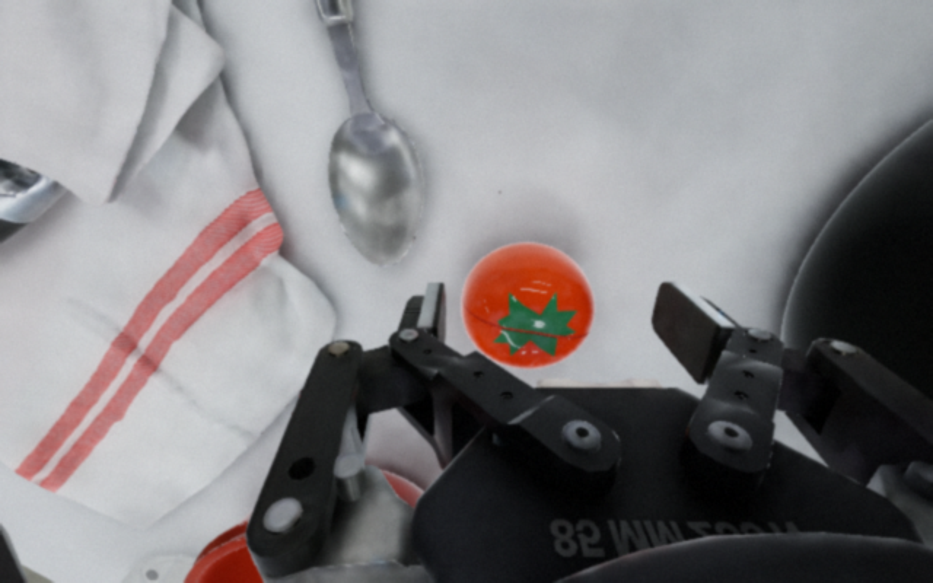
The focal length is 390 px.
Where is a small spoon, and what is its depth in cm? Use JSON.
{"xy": [375, 159], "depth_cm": 17.5}
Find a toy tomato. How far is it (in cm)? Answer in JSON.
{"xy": [528, 330], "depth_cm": 16.4}
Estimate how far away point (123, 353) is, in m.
0.210
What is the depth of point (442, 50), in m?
0.159
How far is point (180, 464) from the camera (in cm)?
24.5
